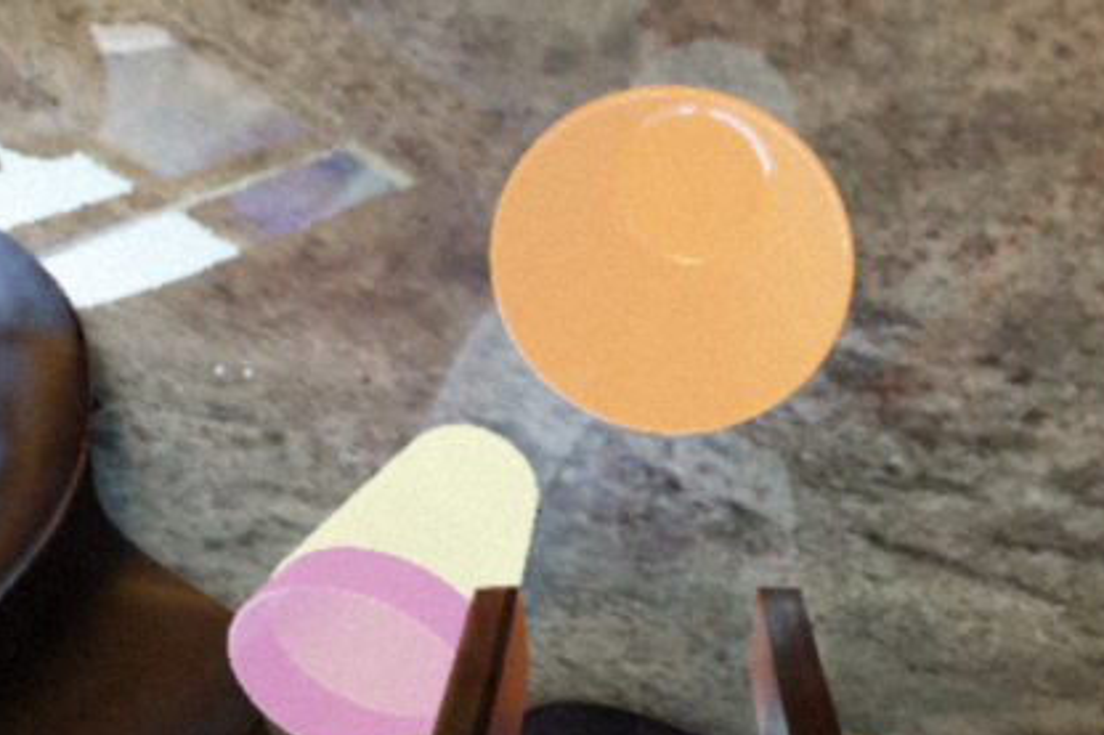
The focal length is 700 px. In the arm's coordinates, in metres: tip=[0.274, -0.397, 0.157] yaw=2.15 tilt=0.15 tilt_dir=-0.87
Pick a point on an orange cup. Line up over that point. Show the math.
Orange cup: at (622, 200)
Where the gripper would land: (691, 307)
Gap right in the image ≈ -0.024 m
Gap up in the image ≈ 0.037 m
Image right, in the arm's axes = (cos(yaw), sin(yaw)) = (cos(2.15), sin(2.15)) = (-0.547, 0.837)
Image up, in the arm's axes = (-sin(yaw), cos(yaw)) = (-0.837, -0.547)
Move = gap right · image right + gap up · image up = -0.024 · (-0.547, 0.837) + 0.037 · (-0.837, -0.547) = (-0.018, -0.040) m
Goal = tip + move = (0.274, -0.397) + (-0.018, -0.040) = (0.256, -0.437) m
Length of the move = √((-0.018)² + (-0.040)²) = 0.044 m
Lined up to begin with (within 0.02 m)? 0.044 ≥ 0.02, so no
